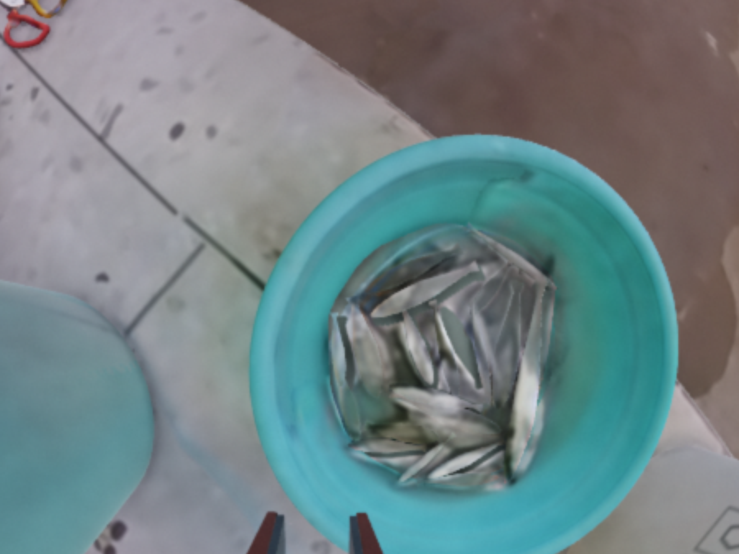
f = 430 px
- tool tip to the small silver fish near (531, 357) (cm): 23.6
- sideways offset of pixel (119, 221) from fingertips (cm; count left as positive): 19.6
- pixel (242, 158) offset from fingertips (cm; count left and up and forward as positive): [7.2, 23.8, 19.7]
- left/right shift for pixel (370, 143) (cm; count left as positive): -4.4
- forward gap from the gripper tips along the gripper's pointing direction to the small teal basin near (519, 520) (cm): 12.4
